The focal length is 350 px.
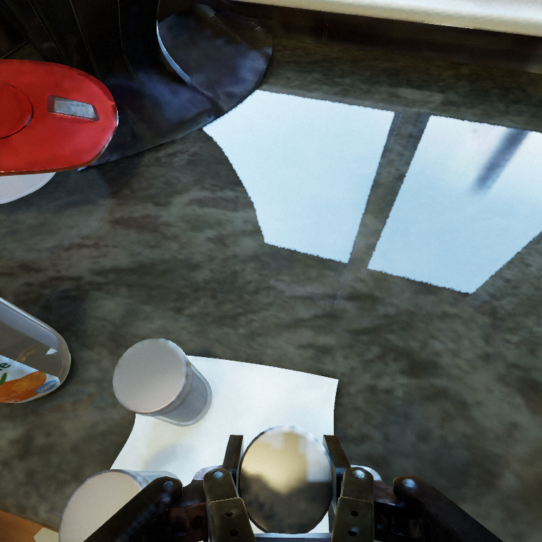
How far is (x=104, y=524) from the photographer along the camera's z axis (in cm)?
11.4

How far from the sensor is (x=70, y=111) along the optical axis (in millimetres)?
342

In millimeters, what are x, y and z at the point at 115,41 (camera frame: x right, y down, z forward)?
(-201, -295, 453)

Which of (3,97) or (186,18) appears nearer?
(3,97)

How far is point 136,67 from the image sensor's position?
1.469 ft

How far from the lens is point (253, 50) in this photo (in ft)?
1.634

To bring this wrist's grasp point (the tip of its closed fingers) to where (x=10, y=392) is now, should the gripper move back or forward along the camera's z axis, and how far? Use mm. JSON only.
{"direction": "forward", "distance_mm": 61}

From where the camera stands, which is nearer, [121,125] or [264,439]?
[264,439]

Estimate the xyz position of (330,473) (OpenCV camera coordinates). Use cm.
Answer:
(2.7, 9.2, 15.9)

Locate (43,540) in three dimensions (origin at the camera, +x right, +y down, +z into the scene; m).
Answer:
(-0.632, 0.747, 0.974)

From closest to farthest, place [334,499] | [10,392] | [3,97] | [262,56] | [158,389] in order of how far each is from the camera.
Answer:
[334,499]
[158,389]
[10,392]
[3,97]
[262,56]

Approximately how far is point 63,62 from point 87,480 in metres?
0.525

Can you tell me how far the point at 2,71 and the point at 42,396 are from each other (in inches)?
12.25

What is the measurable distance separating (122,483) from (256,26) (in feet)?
1.924

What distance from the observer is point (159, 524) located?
0.133 meters

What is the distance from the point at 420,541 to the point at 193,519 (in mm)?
86

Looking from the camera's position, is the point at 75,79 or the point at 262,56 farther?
the point at 262,56

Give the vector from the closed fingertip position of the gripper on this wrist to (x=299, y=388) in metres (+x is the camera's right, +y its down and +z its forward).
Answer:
(0.017, -0.001, 0.098)

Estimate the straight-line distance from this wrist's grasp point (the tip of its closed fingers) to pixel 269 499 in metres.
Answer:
0.035

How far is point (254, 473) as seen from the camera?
159mm

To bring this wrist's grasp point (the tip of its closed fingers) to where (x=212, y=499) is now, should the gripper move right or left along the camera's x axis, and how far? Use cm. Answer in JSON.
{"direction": "left", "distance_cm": 2.8}

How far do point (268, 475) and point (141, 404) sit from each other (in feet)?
0.275

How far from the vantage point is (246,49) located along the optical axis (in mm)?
499

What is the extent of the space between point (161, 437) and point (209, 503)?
0.166 m

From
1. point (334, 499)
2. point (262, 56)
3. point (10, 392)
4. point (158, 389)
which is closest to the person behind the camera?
point (334, 499)

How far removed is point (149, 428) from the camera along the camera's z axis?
0.902 ft

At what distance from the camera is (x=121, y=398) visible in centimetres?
20.0
